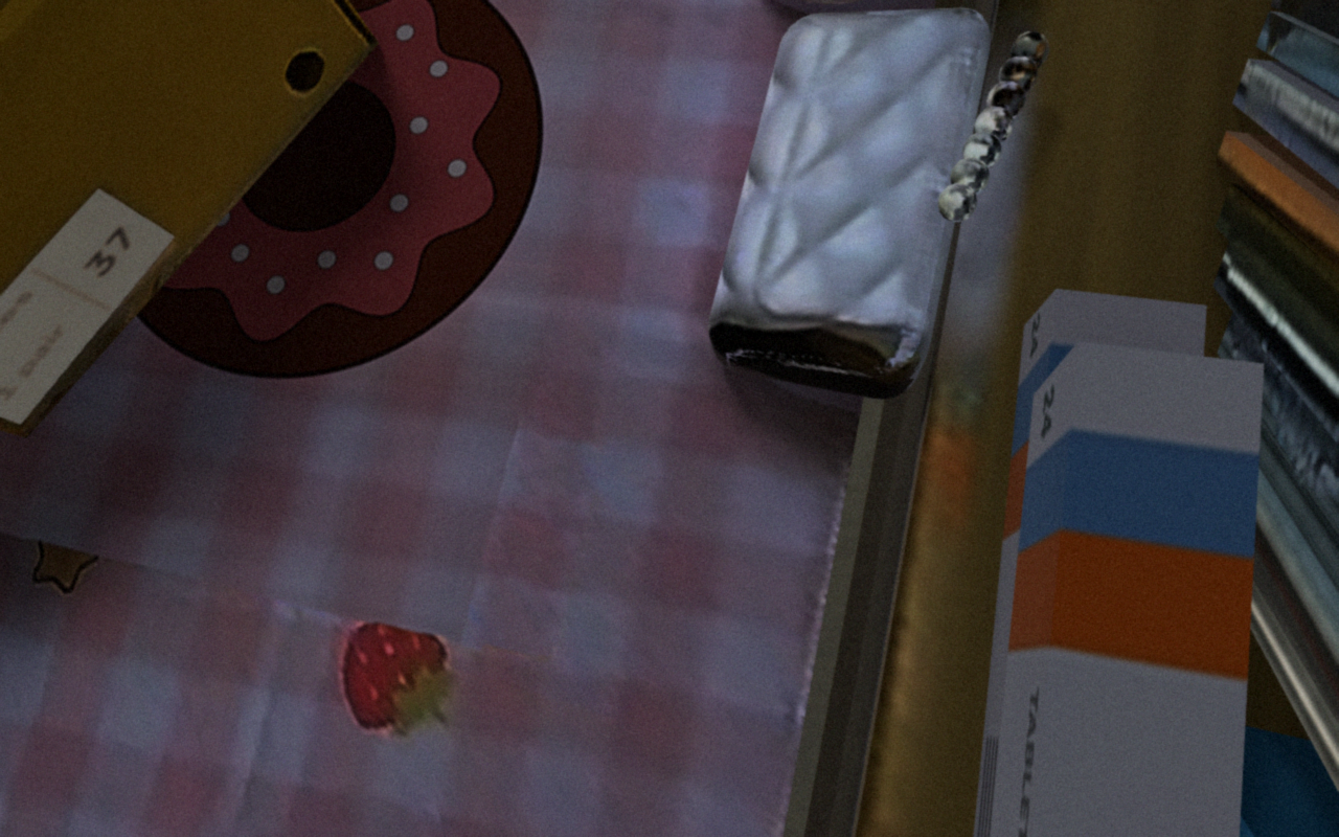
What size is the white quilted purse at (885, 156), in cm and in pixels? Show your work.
Real size ~ 12.6 cm
Edge pixels: (826, 389), (924, 9)
Size in pixels = sqrt((924 - 826)**2 + (389 - 9)**2) = 392 px
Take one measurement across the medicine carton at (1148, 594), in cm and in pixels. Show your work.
Real size ~ 4.9 cm
Edge pixels: (1014, 587), (1251, 600)
Size in pixels = sqrt((1251 - 1014)**2 + (600 - 587)**2) = 237 px
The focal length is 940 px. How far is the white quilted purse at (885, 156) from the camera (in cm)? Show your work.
Depth = focal length * real size / size in pixels = 940 * 12.6 / 392 = 30.2 cm
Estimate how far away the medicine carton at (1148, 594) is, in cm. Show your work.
Depth = focal length * real size / size in pixels = 940 * 4.9 / 237 = 19.4 cm
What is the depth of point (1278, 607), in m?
0.220
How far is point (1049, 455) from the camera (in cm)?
20.8
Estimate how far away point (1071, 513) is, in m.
0.190
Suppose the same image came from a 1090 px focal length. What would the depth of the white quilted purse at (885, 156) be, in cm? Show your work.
Depth = focal length * real size / size in pixels = 1090 * 12.6 / 392 = 35.0 cm
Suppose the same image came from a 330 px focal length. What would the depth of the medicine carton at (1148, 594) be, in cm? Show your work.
Depth = focal length * real size / size in pixels = 330 * 4.9 / 237 = 6.8 cm
